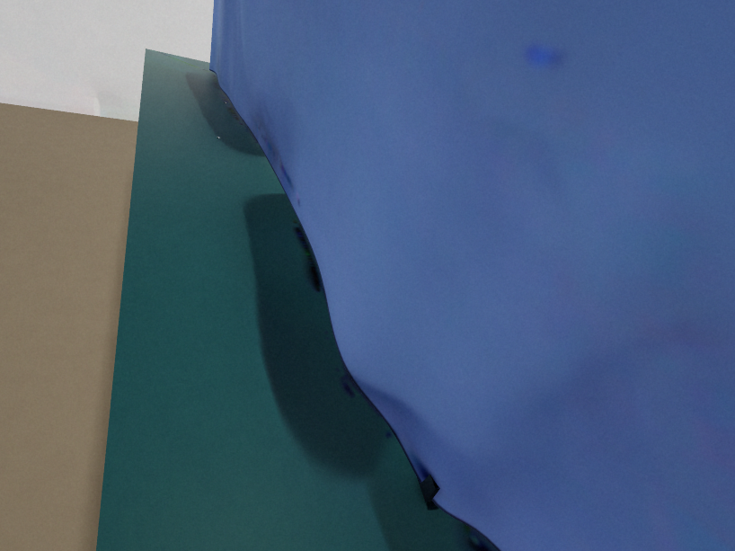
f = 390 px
Operator: What is the depth separation between the spot at pixel (595,410) and the spot at pixel (471,217), the farther of the two, in cm?
Robot: 4.6 centimetres
Operator: I'm checking: the spot at pixel (509,314) further than 50 centimetres from the camera? (yes/no)
Robot: No
Operator: Find the depth of the spot at pixel (496,378). In cm, please.
Robot: 30.6 centimetres
Operator: Which of the spot at pixel (530,100) and the spot at pixel (235,24) is the camera farther from?
Robot: The spot at pixel (235,24)
Operator: What depth does the camera see the spot at pixel (725,92) at, in cm?
Robot: 17.7 centimetres
Operator: Determine the distance from the spot at pixel (509,314) to the spot at pixel (595,410). In cm, please.
Robot: 8.0 centimetres
